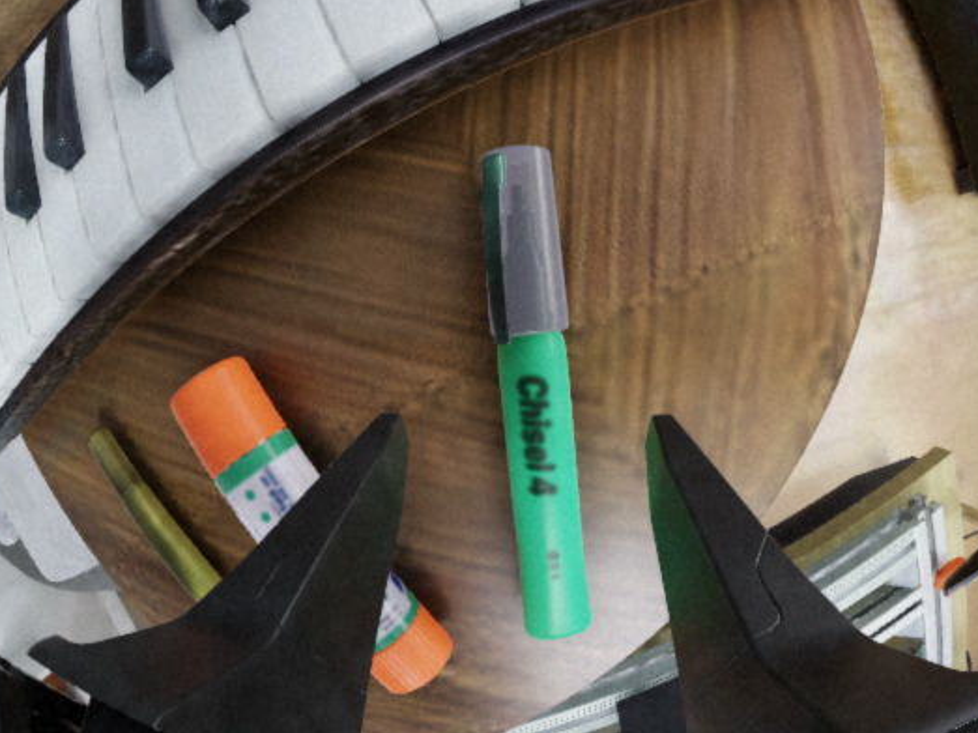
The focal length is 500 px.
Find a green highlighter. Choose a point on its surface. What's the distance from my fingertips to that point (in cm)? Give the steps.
Where the fingertips would meet: at (525, 432), depth ≈ 10.0 cm
Green highlighter: at (535, 412), depth ≈ 11.1 cm
Forward = object depth - fingertip depth = 11.1 - 10.0 = 1.1 cm
Right of the fingertips ≈ 0.2 cm
Down from the fingertips ≈ -0.3 cm
Distance = √(forward² + right² + down²) = √(1.1² + 0.2² + (-0.3)²) = 1.2 cm
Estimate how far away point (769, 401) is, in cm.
13.1
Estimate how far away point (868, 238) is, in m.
0.126
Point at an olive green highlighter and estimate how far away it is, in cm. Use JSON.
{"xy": [193, 580], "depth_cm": 11.9}
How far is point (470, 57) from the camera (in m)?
0.089
